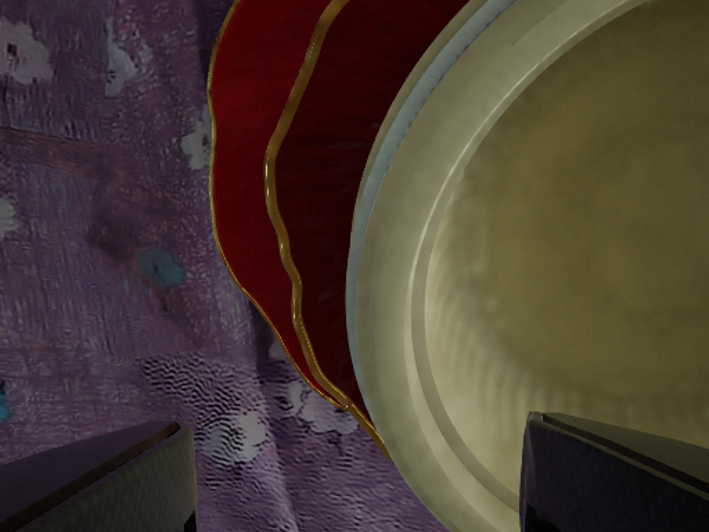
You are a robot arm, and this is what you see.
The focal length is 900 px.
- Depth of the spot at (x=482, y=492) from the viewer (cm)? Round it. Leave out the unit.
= 19
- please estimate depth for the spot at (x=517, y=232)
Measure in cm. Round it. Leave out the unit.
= 21
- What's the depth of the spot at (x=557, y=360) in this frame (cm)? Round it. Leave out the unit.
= 23
